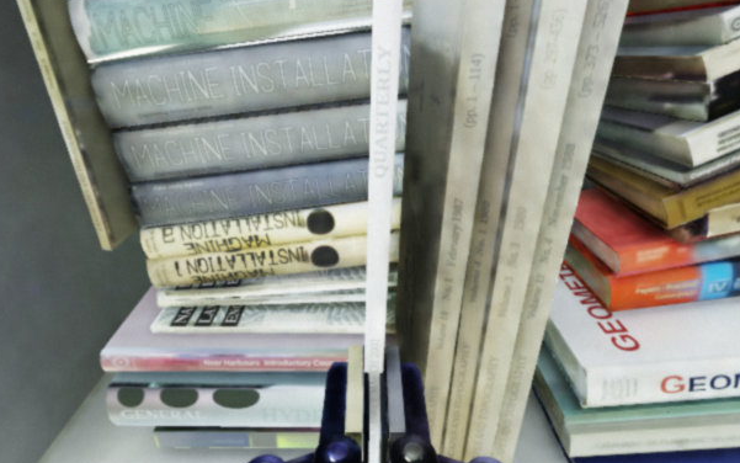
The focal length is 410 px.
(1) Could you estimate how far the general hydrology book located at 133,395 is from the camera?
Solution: 31.8 centimetres
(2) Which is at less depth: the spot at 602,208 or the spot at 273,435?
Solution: The spot at 273,435
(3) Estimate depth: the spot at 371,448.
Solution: 14.7 centimetres
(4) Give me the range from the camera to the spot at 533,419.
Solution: 41.4 centimetres
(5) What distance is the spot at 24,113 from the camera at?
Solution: 34.5 centimetres
